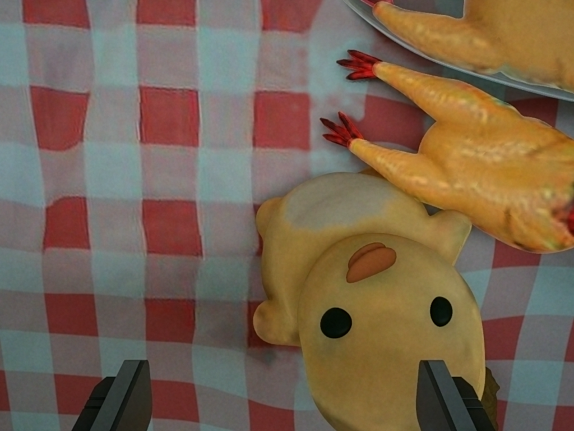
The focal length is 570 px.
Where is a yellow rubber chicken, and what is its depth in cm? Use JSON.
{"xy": [527, 205], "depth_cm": 30.9}
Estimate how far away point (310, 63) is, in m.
0.392
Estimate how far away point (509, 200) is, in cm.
31.5
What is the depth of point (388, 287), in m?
0.260
